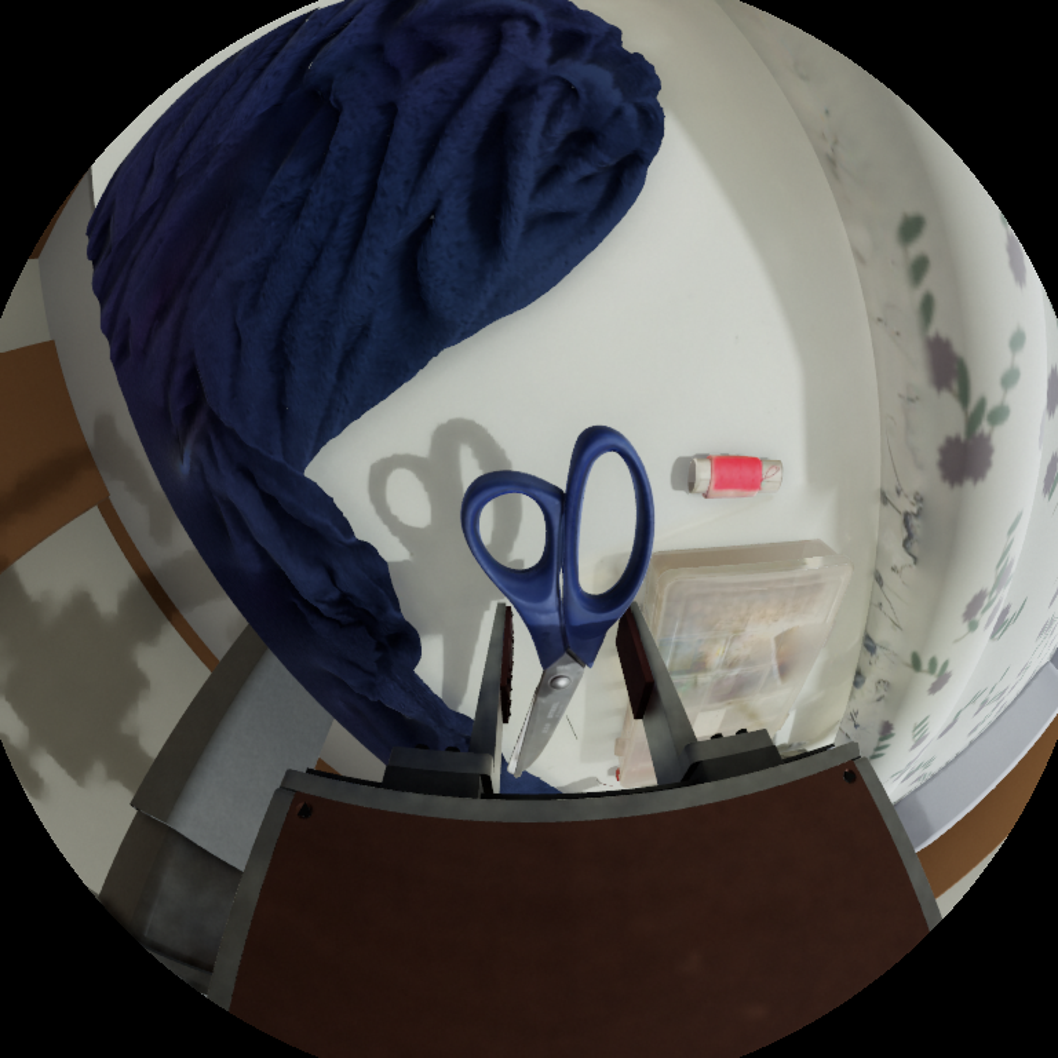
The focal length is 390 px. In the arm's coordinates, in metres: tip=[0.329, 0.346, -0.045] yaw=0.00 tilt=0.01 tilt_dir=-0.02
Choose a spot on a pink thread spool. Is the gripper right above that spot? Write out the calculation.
Pink thread spool: pixel (711, 480)
Where the gripper would land: (558, 563)
Gap right in the image ≈ 0.070 m
Gap up in the image ≈ 0.051 m
Image right, in the arm's axes = (cos(yaw), sin(yaw)) = (cos(0.00), sin(0.00)) = (1.000, 0.000)
Image up, in the arm's axes = (-sin(yaw), cos(yaw)) = (0.000, 1.000)
Move = gap right · image right + gap up · image up = 0.070 · (1.000, 0.000) + 0.051 · (0.000, 1.000) = (0.070, 0.051) m
Goal = tip + move = (0.329, 0.346) + (0.070, 0.051) = (0.399, 0.397) m
Length of the move = √(0.070² + 0.051²) = 0.087 m
Lined up (within 0.02 m)? 0.087 ≥ 0.02, so no
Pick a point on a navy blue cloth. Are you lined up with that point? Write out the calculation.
Navy blue cloth: pixel (460, 218)
Where the gripper would land: (558, 563)
Gap right in the image ≈ -0.040 m
Gap up in the image ≈ 0.156 m
Image right, in the arm's axes = (cos(yaw), sin(yaw)) = (cos(0.00), sin(0.00)) = (1.000, 0.000)
Image up, in the arm's axes = (-sin(yaw), cos(yaw)) = (0.000, 1.000)
Move = gap right · image right + gap up · image up = -0.040 · (1.000, 0.000) + 0.156 · (0.000, 1.000) = (-0.040, 0.156) m
Goal = tip + move = (0.329, 0.346) + (-0.040, 0.156) = (0.289, 0.502) m
Length of the move = √((-0.040)² + 0.156²) = 0.161 m
Lined up (within 0.02 m)? 0.161 ≥ 0.02, so no
